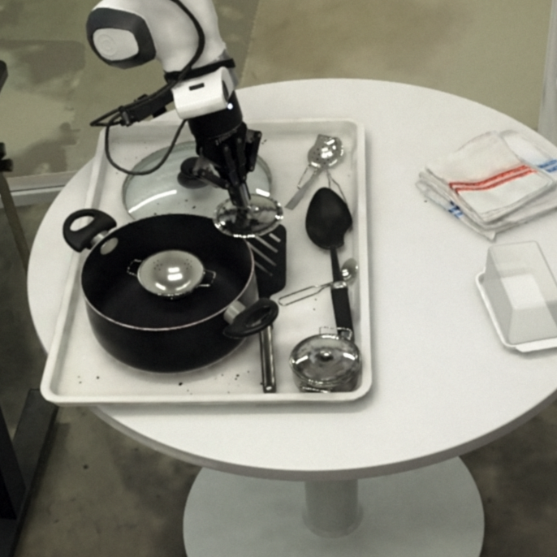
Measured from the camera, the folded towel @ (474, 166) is 2.0 meters away.
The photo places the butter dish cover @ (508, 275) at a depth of 1.7 meters.
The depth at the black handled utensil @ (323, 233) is 1.9 meters.
